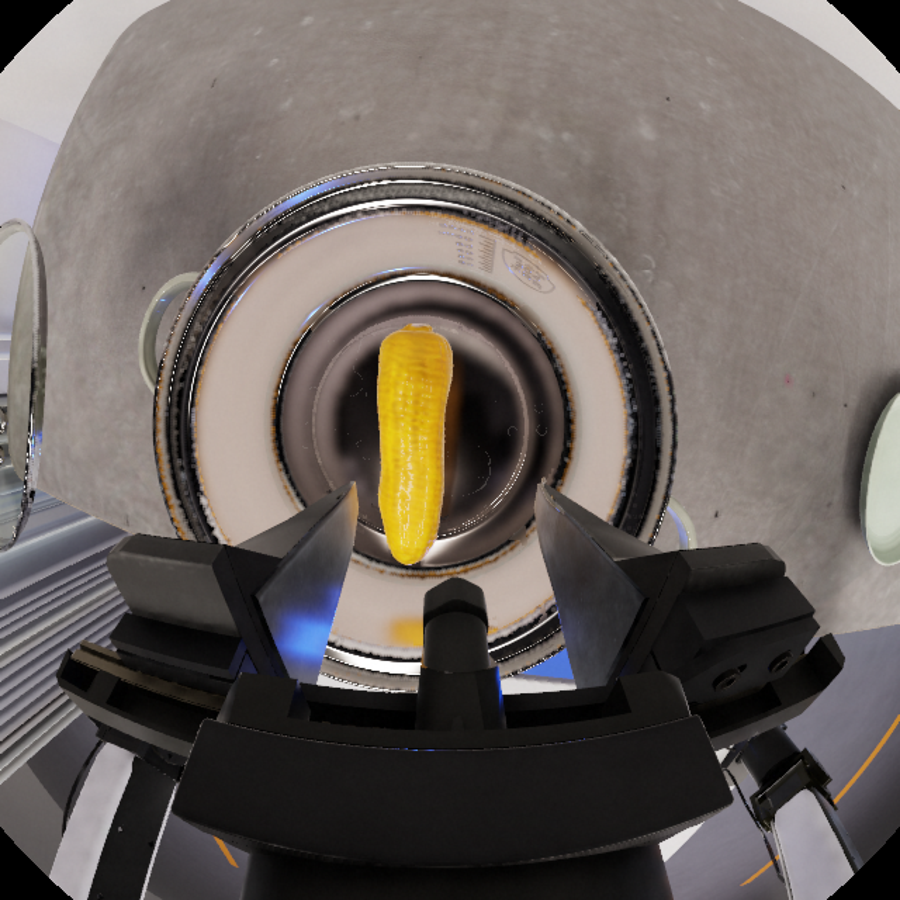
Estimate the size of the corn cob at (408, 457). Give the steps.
True size ~ 12.7 cm
Edge pixels: (401, 562), (418, 323)
Size in the image = sqrt((418 - 401)**2 + (562 - 323)**2) = 240 px
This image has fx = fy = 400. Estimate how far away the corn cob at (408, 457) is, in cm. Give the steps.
Distance = focal length * true size / size in the image = 400 * 12.7 / 240 = 21.2 cm
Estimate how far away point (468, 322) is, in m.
0.227
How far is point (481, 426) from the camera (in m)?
0.232
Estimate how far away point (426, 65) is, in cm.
23.9
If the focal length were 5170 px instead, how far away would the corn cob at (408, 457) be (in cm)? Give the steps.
Distance = focal length * true size / size in the image = 5170 * 12.7 / 240 = 273.6 cm
